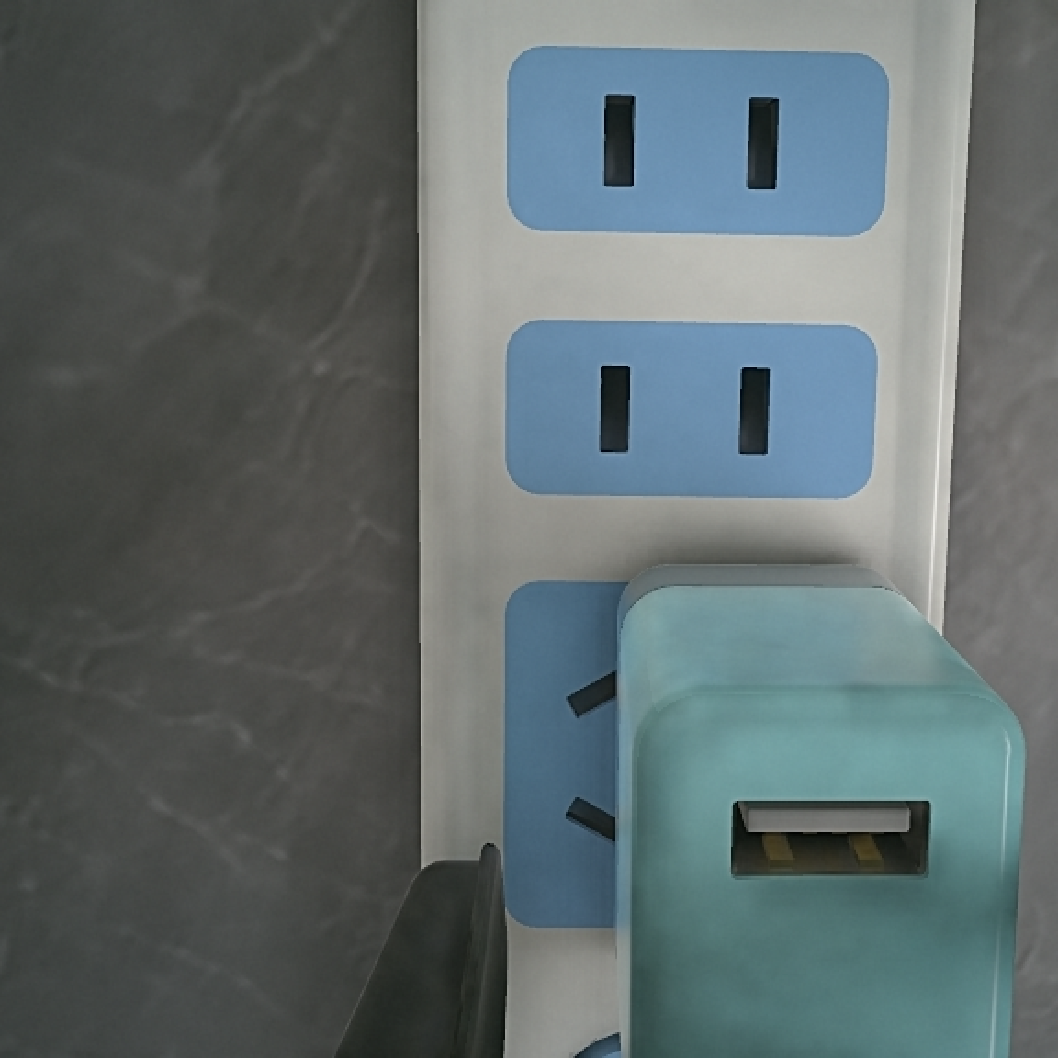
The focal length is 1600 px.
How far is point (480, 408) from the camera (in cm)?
14.6
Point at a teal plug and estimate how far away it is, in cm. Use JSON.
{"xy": [812, 805], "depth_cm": 10.7}
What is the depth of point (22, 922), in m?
0.18
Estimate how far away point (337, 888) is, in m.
0.18
